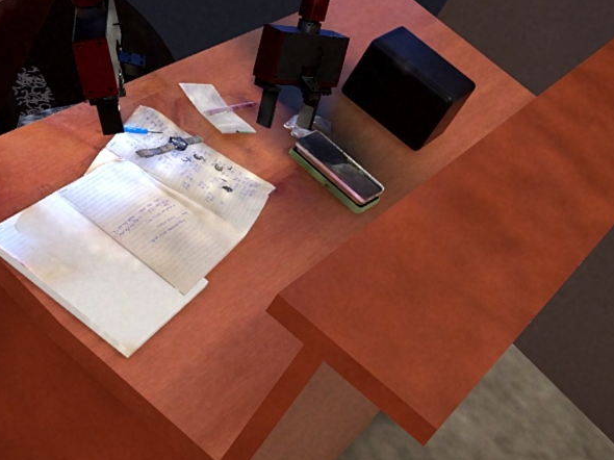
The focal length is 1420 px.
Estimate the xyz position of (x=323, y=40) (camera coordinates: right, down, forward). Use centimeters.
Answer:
(2.5, -29.8, 224.1)

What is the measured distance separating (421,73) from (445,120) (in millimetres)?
112

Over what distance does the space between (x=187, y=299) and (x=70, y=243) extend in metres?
0.179

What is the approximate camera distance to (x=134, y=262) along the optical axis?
6.420 ft

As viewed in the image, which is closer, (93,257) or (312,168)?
(93,257)

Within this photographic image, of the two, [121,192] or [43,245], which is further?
[121,192]

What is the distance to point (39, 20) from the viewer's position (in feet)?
7.452

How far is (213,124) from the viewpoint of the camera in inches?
92.43

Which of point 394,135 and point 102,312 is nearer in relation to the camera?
point 102,312

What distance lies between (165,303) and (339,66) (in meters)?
0.568

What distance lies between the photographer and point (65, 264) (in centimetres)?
187.8

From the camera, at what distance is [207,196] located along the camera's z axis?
7.075ft

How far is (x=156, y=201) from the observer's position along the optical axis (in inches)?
81.56

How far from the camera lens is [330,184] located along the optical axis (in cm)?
238.4

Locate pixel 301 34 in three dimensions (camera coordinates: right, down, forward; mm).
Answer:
(-9, -302, 2205)

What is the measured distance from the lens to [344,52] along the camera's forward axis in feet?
7.494

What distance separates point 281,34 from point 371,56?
469mm
